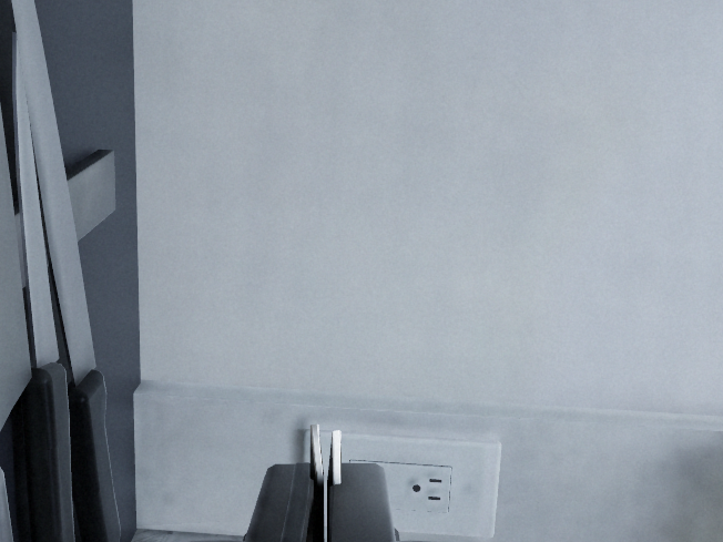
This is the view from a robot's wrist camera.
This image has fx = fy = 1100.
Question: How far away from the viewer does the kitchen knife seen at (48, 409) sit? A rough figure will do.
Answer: 0.50 m.

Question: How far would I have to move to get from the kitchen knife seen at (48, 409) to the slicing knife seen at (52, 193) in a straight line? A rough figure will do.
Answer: 0.10 m.

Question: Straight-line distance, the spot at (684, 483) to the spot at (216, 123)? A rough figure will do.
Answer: 0.38 m.

